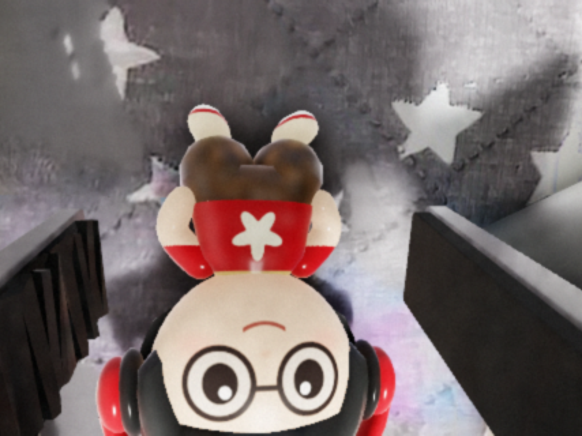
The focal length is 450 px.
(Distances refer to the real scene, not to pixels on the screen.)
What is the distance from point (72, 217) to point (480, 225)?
0.115m

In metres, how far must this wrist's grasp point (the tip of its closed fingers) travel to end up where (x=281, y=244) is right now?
0.022

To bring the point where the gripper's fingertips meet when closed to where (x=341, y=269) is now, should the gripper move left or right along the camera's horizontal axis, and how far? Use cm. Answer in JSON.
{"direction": "right", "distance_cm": 2.1}

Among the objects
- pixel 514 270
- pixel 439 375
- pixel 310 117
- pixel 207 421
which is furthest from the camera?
pixel 439 375

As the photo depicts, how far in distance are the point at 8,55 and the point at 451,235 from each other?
12.4 centimetres

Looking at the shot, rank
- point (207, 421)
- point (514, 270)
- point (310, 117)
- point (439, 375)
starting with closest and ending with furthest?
point (514, 270)
point (207, 421)
point (310, 117)
point (439, 375)

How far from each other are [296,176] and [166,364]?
52 millimetres

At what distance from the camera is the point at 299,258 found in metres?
0.111

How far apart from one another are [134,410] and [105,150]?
0.071 m

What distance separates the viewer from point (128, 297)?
0.432ft

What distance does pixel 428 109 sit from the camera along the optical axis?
0.134 metres

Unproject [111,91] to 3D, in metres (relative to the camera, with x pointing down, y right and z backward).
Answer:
(-0.035, -0.051, -0.125)

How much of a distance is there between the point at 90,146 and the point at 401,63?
0.093 meters

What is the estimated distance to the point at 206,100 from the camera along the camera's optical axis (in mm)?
128

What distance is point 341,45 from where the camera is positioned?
12.9cm

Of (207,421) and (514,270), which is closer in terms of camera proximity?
(514,270)

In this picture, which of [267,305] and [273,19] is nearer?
[267,305]

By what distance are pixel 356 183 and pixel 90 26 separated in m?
0.087

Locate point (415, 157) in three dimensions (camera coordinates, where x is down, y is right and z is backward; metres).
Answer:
(-0.018, 0.037, -0.135)

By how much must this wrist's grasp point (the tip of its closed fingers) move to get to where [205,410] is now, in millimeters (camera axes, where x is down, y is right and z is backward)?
(31, -11, -4)

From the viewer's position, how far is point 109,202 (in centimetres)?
12.8

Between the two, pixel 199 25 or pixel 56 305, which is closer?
pixel 56 305

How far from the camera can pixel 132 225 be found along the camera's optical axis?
0.129 m

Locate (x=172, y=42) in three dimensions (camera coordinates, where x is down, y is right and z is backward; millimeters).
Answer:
(-49, -33, -125)

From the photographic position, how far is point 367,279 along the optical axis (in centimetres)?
13.8

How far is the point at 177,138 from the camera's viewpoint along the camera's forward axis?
0.420ft

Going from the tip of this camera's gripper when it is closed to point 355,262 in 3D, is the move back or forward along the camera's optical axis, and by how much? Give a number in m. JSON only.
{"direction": "forward", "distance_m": 0.052}
